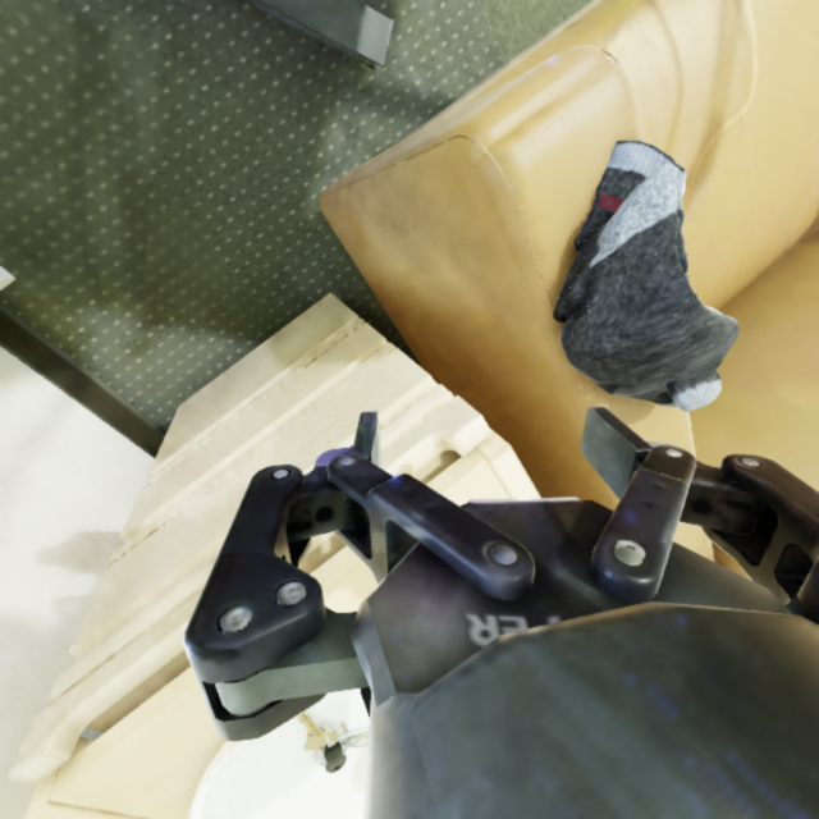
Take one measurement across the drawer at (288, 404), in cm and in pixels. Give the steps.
Actual size ≈ 38.4 cm
Edges: (122, 530), (381, 334)
Apparent size = √((381 - 122)² + (530 - 334)²) = 325 px
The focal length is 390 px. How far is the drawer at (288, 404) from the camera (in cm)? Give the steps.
Distance from the camera = focal length · actual size / apparent size = 390 · 38.4 / 325 = 46.1 cm
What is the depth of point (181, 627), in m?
0.270
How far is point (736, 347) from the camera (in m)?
0.629
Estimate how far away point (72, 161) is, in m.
0.650
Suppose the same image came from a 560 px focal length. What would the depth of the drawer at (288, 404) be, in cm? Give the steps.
Distance from the camera = focal length · actual size / apparent size = 560 · 38.4 / 325 = 66.2 cm
